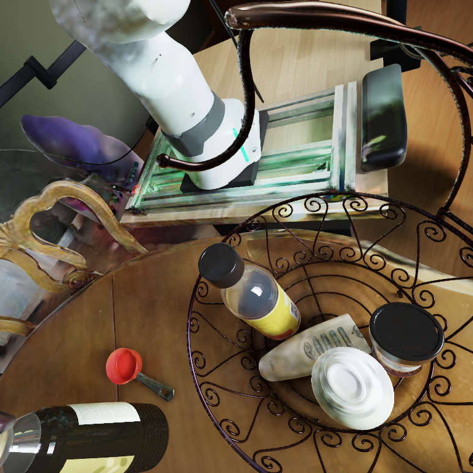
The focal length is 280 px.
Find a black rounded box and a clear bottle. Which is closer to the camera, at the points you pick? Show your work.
Black rounded box: pixel (380, 145), depth ≈ 46.2 cm
Clear bottle: pixel (268, 313), depth ≈ 29.9 cm
Depths: 29.9 < 46.2
Closer: clear bottle
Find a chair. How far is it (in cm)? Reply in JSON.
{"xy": [20, 234], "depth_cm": 69.1}
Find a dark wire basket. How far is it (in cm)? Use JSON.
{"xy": [282, 13], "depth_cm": 7.8}
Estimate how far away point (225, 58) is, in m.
0.922
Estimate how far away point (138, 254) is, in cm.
84.3
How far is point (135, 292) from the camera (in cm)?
58.2
